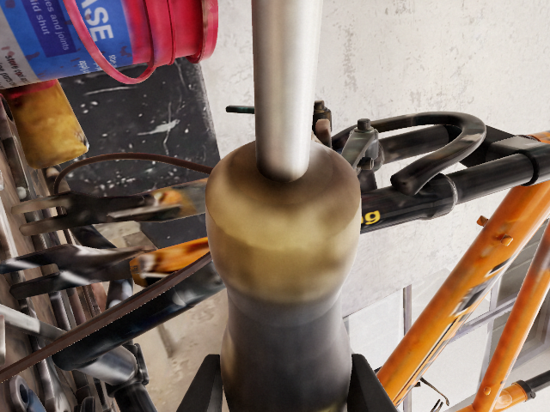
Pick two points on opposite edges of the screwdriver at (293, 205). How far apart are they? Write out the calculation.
Physical size ~ 2.1 cm
Edge pixels: (205, 205), (360, 205)
Apparent size = 360 - 205 = 155 px
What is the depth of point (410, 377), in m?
0.585
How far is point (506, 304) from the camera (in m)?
1.476
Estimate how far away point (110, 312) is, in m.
0.168
